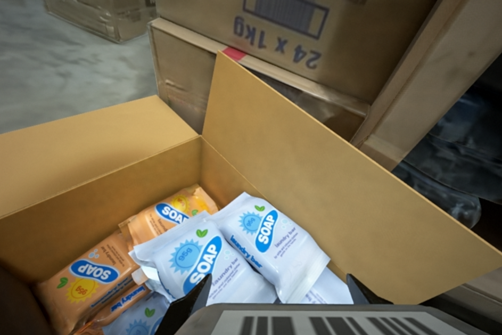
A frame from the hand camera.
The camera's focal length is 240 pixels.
> Should the end effector go left or right so it's aligned with the orange soap packet at (79, 280)?
left
> How far forward until the jaws are level with the orange packet at (132, 295), in mm? Number only.
168
> What planar nudge makes the fingers point straight at the orange packet at (132, 295), in mm?
left 209 and down 158
> Determine, in the wrist camera frame, whether the TCP must shift up or down to point straight at the surface at (385, 176).
up
> How far does the hand have to reach forward to get level with the white soap packet at (287, 264), in mm? Number only.
85
> In this wrist-cam shot, should you move up or down to point straight at the orange soap packet at (79, 280)?
down
> The gripper should point straight at the surface at (84, 146). How far must it move in each in-plane direction, in mm?
left 243 and up 64
> what correction lines the end effector up with the surface at (332, 136)? horizontal and vertical
Answer in mm.
right 53 and up 82
